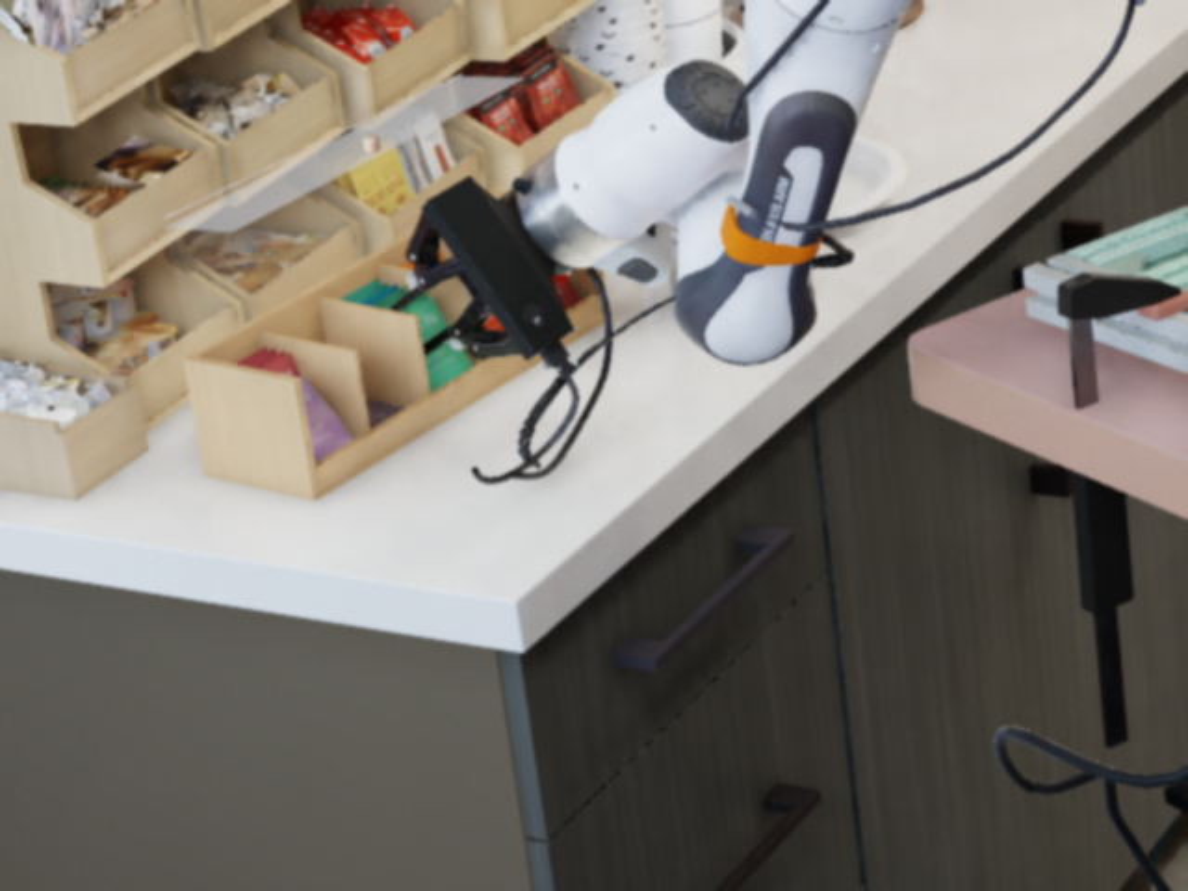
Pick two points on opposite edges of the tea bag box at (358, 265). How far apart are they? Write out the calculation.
Physical span ≈ 22.5 cm
Opposite edges: (299, 157), (443, 422)
Span in pixels = sqrt((443 - 299)^2 + (422 - 157)^2) = 302 px
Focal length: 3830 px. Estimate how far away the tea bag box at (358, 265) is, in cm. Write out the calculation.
Depth = focal length * physical span / span in pixels = 3830 * 22.5 / 302 = 285.3 cm
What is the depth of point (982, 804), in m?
3.334
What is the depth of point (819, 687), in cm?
304.1
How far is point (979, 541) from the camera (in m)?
3.266
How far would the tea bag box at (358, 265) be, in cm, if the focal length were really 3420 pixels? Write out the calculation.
Depth = focal length * physical span / span in pixels = 3420 * 22.5 / 302 = 254.8 cm
